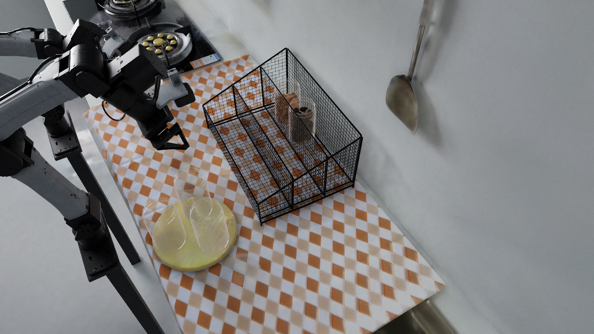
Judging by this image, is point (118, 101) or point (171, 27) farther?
point (171, 27)

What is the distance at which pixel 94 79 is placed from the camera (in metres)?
0.776

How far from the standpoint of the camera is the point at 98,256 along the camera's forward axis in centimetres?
112.1

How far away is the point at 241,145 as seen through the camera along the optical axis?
136.6 centimetres

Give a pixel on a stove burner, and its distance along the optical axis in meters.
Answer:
(158, 28), 1.760 meters

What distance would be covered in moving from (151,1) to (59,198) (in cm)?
117.8

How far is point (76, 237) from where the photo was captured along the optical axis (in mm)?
1066

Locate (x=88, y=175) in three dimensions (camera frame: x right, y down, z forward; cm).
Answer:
(-73.5, 2.9, 156.4)

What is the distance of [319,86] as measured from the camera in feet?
4.064

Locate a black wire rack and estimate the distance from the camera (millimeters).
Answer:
(354,177), 1238 millimeters

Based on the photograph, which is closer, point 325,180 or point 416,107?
point 416,107

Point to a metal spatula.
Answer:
[399,86]

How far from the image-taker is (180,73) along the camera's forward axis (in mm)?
1613

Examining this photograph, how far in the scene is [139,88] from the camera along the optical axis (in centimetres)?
83.1

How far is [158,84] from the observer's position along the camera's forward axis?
2.682ft

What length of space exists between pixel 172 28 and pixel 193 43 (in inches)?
4.55

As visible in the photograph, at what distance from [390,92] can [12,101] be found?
2.390 ft

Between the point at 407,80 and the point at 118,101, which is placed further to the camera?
the point at 407,80

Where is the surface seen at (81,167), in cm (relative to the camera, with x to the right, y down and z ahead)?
(-74.2, 0.1, 152.6)

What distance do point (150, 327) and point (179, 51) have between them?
3.311ft
